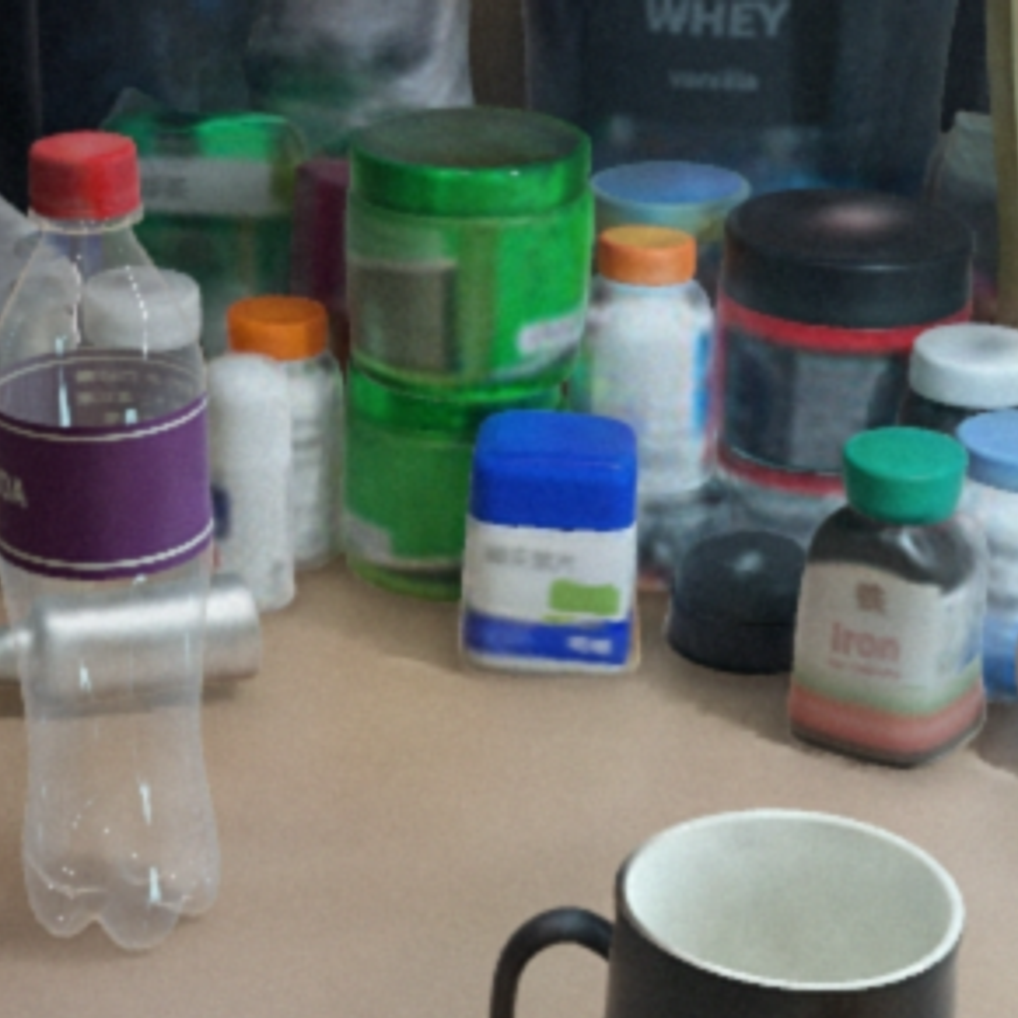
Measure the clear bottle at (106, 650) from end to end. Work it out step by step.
Physical size: about 23.0 cm
Endpoints: (86, 221), (121, 944)
Size in the image = sqrt((121 - 86)^2 + (944 - 221)^2) = 724 px
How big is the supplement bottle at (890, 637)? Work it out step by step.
Physical size: about 8.8 cm
Endpoints: (883, 765), (898, 524)
Size in the image = sqrt((898 - 883)^2 + (765 - 524)^2) = 241 px
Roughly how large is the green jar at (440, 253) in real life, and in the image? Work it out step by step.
Physical size: about 9.4 cm
Endpoints: (347, 253), (591, 253)
Size in the image = 591 - 347 = 244 px
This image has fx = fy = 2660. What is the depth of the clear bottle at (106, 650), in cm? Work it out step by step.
Distance = focal length * physical size / size in the image = 2660 * 23.0 / 724 = 84.5 cm
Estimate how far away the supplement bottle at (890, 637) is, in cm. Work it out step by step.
Distance = focal length * physical size / size in the image = 2660 * 8.8 / 241 = 97.1 cm
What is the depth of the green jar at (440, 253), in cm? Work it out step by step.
Distance = focal length * physical size / size in the image = 2660 * 9.4 / 244 = 102.5 cm
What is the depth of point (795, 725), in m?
0.960
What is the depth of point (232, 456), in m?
1.039
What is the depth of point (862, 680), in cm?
93.4
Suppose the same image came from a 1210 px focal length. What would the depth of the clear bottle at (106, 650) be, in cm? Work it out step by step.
Distance = focal length * physical size / size in the image = 1210 * 23.0 / 724 = 38.4 cm
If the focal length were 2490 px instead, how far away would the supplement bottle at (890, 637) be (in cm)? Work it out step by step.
Distance = focal length * physical size / size in the image = 2490 * 8.8 / 241 = 90.9 cm
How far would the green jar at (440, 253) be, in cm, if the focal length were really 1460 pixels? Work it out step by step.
Distance = focal length * physical size / size in the image = 1460 * 9.4 / 244 = 56.2 cm
